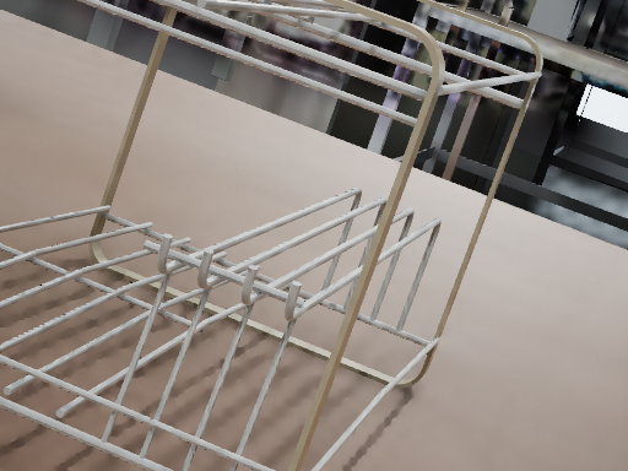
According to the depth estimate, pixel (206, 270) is 0.47 m from the camera.
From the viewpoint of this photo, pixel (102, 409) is 0.60 m away.
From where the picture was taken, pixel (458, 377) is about 0.83 m away.
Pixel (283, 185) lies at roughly 1.21 m from the camera.
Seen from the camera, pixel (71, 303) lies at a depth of 0.72 m.
